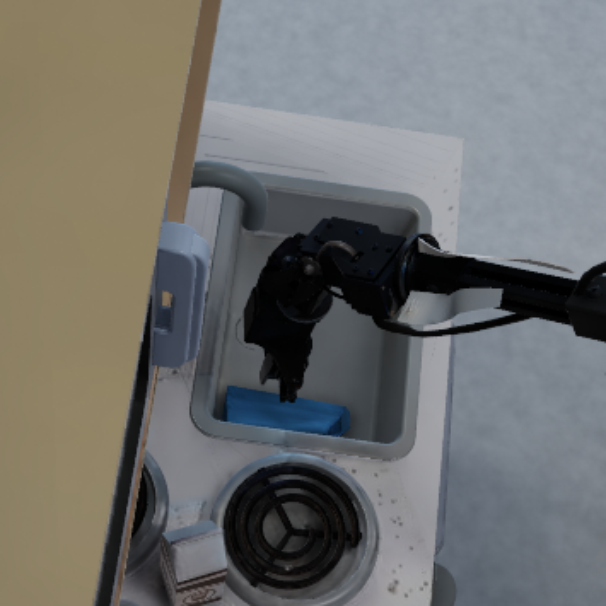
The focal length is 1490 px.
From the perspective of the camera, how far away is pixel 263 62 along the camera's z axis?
7.083 feet

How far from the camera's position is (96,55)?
81.4cm

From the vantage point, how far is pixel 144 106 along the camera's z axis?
801mm

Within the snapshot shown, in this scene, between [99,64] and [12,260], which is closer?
[12,260]

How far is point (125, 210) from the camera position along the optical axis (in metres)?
0.767

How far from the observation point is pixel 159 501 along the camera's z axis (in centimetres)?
115.7

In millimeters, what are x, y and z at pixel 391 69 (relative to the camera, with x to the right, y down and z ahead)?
(128, -338, 2178)

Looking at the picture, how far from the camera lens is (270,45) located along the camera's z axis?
2176mm

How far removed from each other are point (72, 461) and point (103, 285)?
96 millimetres

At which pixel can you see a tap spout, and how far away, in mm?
(250, 193), 1110 mm

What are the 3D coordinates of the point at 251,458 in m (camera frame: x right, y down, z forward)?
(-0.041, 0.125, 1.196)

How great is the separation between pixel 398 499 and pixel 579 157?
1059mm

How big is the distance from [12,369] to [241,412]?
21.52 inches

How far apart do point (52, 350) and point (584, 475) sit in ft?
4.196

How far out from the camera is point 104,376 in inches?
28.35

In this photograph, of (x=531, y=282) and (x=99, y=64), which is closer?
(x=99, y=64)

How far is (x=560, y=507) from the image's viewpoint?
1.868 meters
